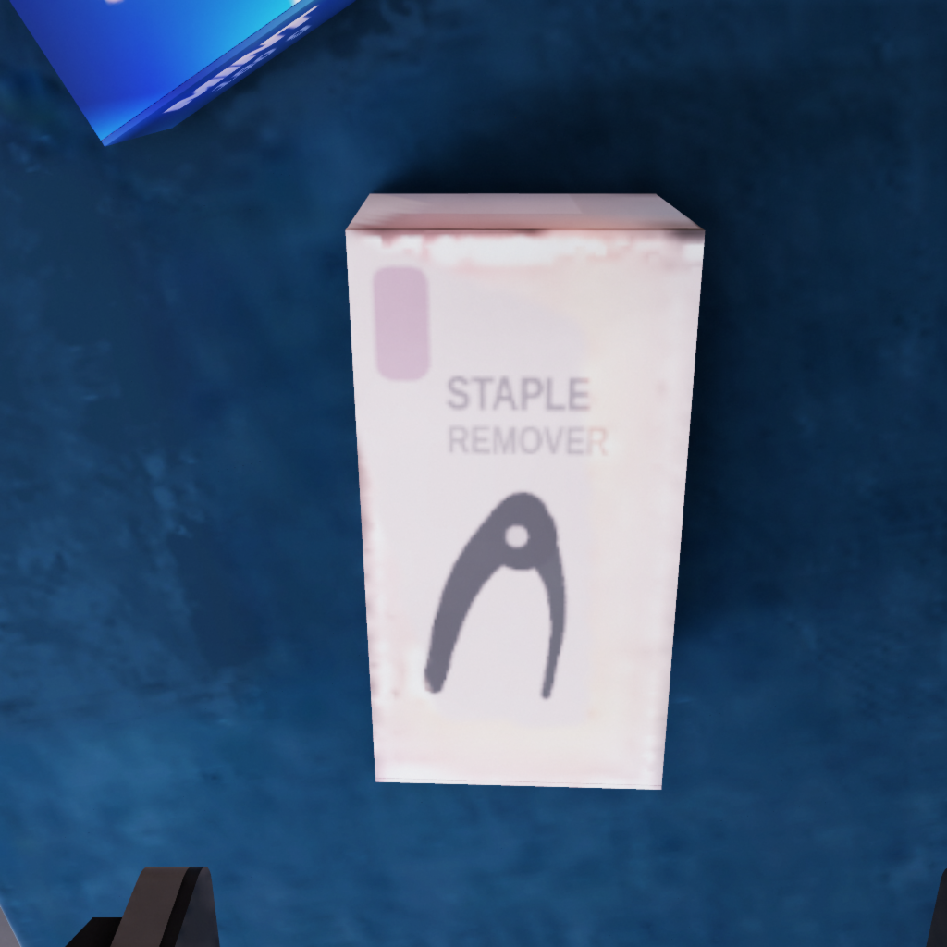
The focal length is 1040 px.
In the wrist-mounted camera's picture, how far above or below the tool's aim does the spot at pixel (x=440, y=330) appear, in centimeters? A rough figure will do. up by 5
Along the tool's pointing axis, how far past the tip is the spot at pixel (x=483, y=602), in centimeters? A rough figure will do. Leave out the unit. 10
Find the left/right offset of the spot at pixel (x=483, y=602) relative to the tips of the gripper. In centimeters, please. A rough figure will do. left by 1
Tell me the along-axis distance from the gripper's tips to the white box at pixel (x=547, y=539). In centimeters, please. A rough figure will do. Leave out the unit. 10
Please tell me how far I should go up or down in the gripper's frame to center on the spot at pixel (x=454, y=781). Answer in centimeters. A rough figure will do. down by 6
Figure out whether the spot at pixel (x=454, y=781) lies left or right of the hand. left
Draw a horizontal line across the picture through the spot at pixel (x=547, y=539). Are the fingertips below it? Yes
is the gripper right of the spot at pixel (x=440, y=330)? Yes
